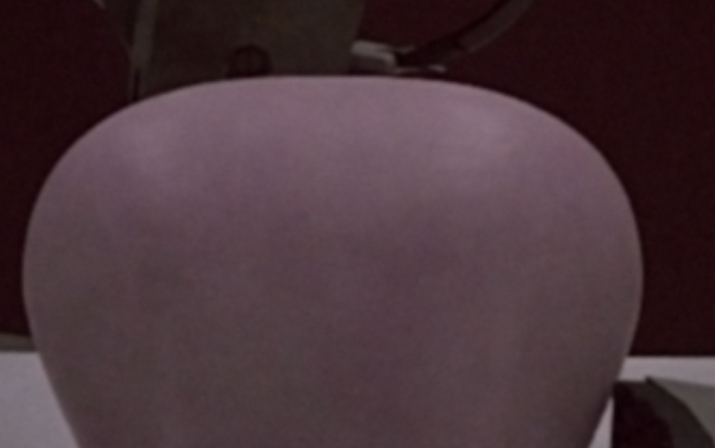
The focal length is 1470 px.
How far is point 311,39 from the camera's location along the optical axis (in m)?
0.276

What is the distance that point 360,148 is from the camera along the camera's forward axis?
0.112m

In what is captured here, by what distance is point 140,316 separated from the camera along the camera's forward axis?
11.3 centimetres

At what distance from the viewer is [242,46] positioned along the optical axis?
277 mm

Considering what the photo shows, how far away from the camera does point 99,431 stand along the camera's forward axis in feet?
0.389

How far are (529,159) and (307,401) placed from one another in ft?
0.083

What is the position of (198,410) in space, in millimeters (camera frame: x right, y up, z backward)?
(-12, -15, -114)

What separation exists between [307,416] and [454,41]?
9.59 inches

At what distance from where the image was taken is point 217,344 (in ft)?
0.369

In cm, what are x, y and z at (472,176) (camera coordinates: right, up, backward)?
(0.9, 0.4, -11.2)

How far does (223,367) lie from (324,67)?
172 millimetres

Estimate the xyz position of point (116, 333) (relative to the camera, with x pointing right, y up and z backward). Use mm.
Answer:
(-19, -8, -114)

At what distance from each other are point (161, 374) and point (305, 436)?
0.012 m

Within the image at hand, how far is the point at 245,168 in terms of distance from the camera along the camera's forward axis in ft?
0.366

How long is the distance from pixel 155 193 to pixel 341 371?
0.020 m

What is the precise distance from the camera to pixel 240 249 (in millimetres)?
111

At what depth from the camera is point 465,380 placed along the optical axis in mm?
113
